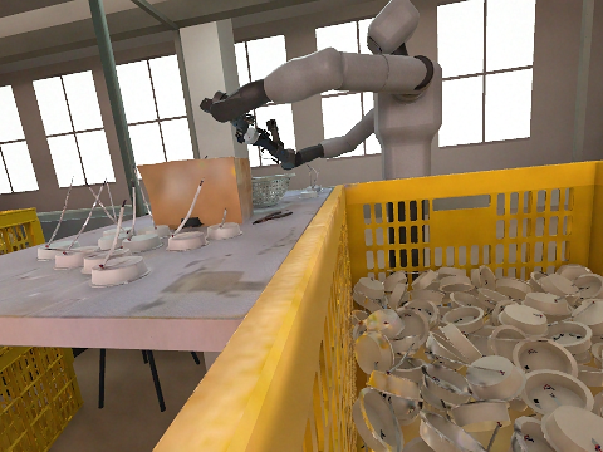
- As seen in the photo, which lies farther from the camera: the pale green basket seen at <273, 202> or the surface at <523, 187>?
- the pale green basket seen at <273, 202>
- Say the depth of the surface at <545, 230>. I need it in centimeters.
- ~71.8 cm
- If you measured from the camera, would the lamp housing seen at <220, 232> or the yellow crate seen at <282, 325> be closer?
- the yellow crate
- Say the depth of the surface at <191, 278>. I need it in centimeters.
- ~37.6 cm
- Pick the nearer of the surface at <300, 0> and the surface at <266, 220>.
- the surface at <266, 220>
